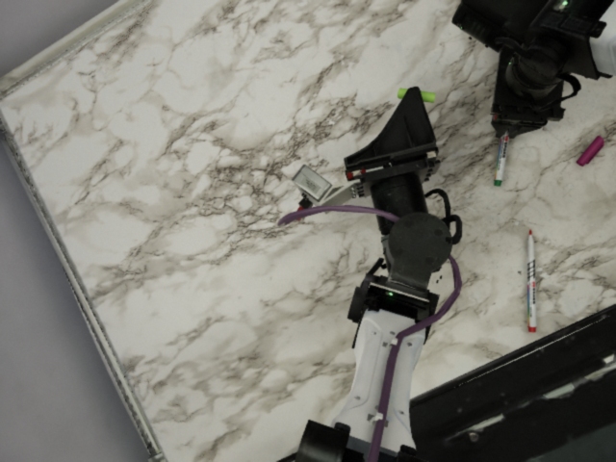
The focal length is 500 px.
The range from the camera to the magenta pen cap at (593, 148) is 65.4 centimeters.
The photo places the white pen at (530, 243) at a depth of 67.0 centimeters.
Relative to the camera, the spot at pixel (465, 325) sits at a depth of 69.3 centimeters.
The range from the camera to the spot at pixel (298, 229) is 73.4 centimeters.
